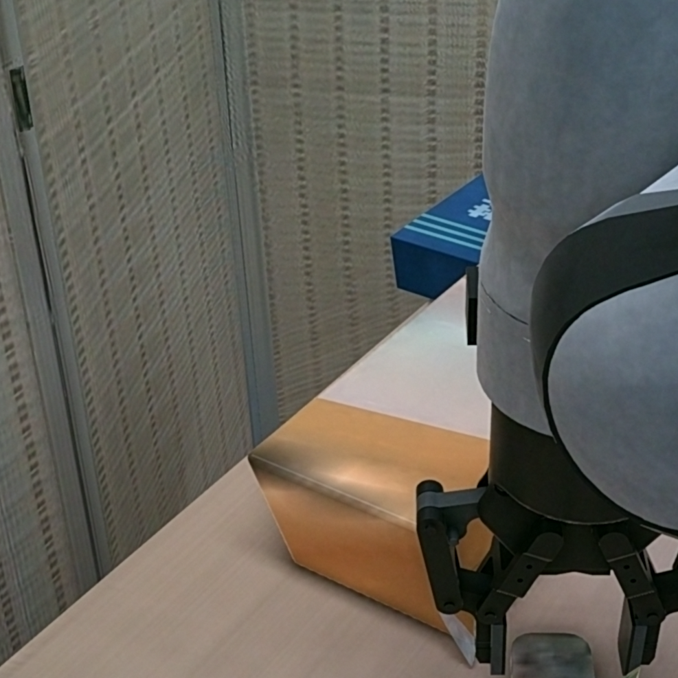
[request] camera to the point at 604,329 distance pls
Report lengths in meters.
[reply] Around 0.302m.
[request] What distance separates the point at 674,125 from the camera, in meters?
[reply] Around 0.379m.
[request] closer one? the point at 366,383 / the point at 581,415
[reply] The point at 581,415.
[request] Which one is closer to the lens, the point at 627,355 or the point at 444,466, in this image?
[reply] The point at 627,355.
